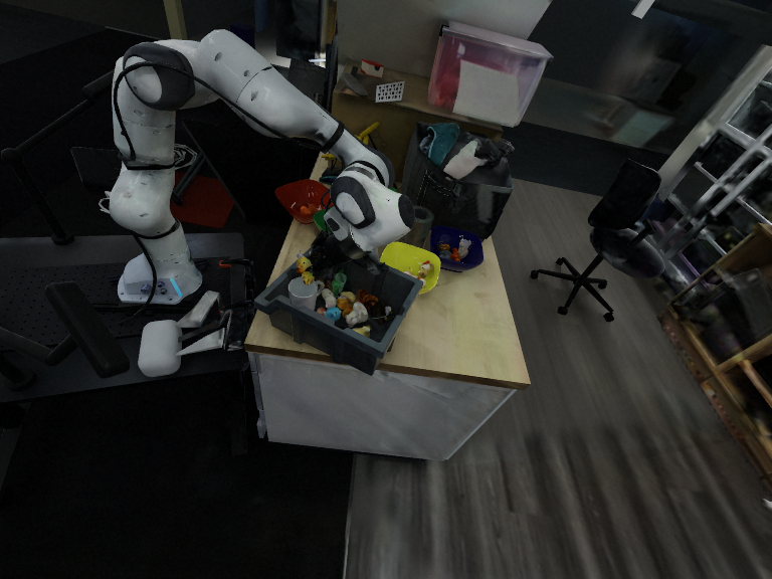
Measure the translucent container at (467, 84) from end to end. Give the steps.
Physical size ≈ 42.5 cm
Edges: (434, 61), (536, 88)
Size in pixels = √((536 − 434)² + (88 − 61)²) = 106 px
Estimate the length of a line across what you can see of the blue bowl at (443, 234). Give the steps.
Physical size ≈ 19.8 cm
Edges: (430, 245), (483, 255)
Size in pixels = √((483 − 430)² + (255 − 245)²) = 54 px
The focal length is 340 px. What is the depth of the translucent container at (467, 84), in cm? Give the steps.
Distance = focal length × physical size / size in pixels = 340 × 42.5 / 106 = 136.3 cm
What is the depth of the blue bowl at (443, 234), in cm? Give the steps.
Distance = focal length × physical size / size in pixels = 340 × 19.8 / 54 = 124.7 cm
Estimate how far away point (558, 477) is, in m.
1.722
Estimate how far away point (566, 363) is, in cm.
223.8
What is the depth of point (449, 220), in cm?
133.9
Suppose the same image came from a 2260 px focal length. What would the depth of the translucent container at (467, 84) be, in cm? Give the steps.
Distance = focal length × physical size / size in pixels = 2260 × 42.5 / 106 = 906.1 cm
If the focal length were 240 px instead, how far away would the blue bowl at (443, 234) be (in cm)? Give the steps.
Distance = focal length × physical size / size in pixels = 240 × 19.8 / 54 = 88.0 cm
